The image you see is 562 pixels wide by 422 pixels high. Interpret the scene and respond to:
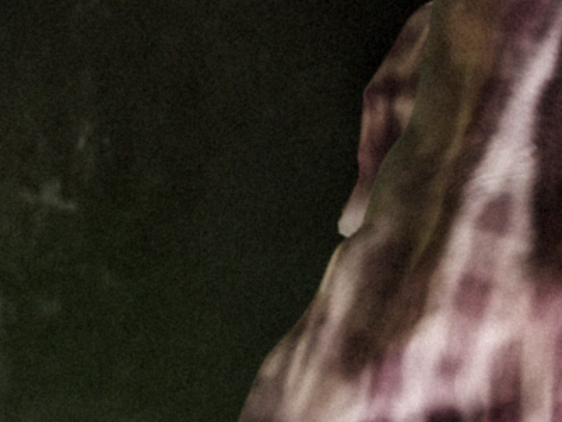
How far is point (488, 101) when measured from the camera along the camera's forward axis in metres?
0.211

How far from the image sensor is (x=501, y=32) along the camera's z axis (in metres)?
0.211

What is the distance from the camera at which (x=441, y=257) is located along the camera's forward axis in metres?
0.214

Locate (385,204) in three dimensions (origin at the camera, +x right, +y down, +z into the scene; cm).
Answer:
(1.9, -0.1, 23.0)

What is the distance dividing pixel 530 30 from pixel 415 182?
0.117 feet

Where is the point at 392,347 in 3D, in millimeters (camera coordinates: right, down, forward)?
(20, 25, 223)

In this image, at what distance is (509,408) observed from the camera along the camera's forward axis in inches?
8.96

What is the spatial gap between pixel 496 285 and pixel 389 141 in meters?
0.104

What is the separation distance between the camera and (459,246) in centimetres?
21.3

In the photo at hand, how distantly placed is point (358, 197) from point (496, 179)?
0.101m

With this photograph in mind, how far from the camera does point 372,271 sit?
0.230 metres

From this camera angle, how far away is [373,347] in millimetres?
227

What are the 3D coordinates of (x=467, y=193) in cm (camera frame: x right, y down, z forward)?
(3.2, -0.3, 21.2)

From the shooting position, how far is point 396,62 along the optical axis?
31.5 cm

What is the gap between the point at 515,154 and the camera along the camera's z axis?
0.215m
